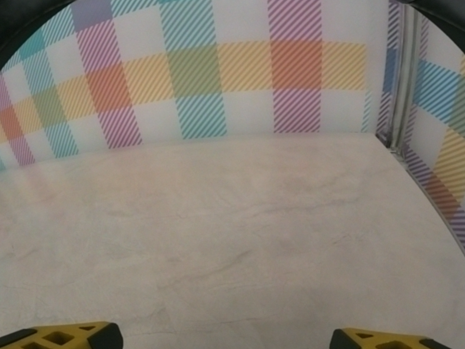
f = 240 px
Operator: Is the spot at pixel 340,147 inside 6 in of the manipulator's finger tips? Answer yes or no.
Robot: no
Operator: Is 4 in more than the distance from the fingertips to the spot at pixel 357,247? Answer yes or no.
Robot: no
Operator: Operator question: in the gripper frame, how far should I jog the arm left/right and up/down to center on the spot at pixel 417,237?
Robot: 7.9 in to the right, then 0.6 in down
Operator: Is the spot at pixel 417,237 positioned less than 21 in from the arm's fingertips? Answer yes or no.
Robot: yes
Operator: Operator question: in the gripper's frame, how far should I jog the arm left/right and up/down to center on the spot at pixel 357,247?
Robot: 4.8 in to the right, then 0.8 in down
